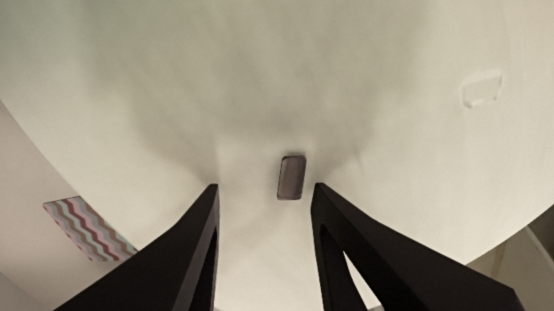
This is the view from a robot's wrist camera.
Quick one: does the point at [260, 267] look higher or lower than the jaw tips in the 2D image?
lower

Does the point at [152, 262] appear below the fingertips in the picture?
yes

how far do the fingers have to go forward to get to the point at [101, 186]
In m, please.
0.007 m

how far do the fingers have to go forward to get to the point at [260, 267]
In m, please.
0.007 m

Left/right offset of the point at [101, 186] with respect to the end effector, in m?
left by 0.066 m

